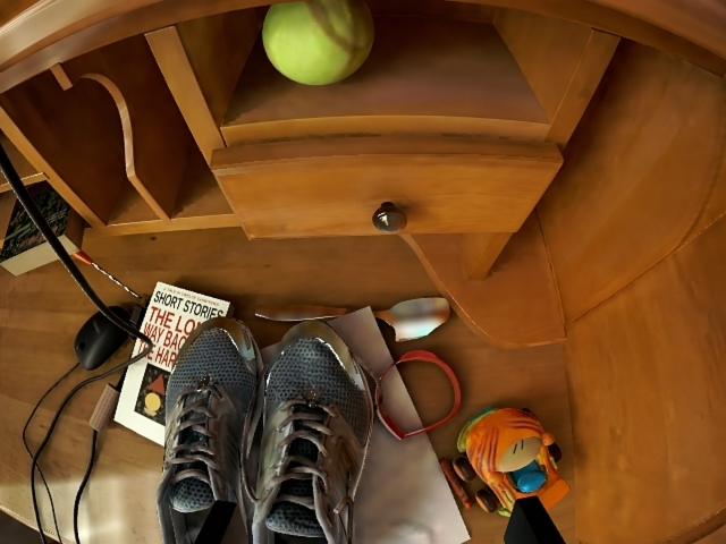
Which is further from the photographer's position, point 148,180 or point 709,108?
point 148,180

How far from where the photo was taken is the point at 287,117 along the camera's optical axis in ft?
0.608

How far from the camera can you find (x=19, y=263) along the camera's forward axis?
23.3 cm

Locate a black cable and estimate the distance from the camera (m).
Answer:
(8, 173), 0.096 m

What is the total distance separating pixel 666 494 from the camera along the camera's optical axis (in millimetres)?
170

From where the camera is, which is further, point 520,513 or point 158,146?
point 158,146

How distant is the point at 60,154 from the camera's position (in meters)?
0.196

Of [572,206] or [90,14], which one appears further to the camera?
[572,206]

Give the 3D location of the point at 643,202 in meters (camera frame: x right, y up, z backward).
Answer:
(0.225, 0.056, -0.226)

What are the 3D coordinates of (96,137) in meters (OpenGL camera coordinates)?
(-0.228, 0.115, -0.237)

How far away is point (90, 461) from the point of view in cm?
30.8

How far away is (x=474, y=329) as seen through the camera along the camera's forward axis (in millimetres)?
378

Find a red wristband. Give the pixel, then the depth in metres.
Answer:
(391,425), 0.322 metres

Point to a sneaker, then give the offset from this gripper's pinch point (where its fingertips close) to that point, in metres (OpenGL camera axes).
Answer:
[311, 458], offset (-0.044, -0.066, -0.148)

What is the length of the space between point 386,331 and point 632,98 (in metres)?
0.335

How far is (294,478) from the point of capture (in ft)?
0.781

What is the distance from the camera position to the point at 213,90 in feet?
0.569

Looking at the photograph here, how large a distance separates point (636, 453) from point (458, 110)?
1.001 ft

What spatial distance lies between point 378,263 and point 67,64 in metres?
0.360

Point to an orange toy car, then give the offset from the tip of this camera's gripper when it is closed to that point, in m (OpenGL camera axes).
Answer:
(524, 447), offset (0.139, -0.078, -0.169)

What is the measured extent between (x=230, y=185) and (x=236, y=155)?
0.70 inches
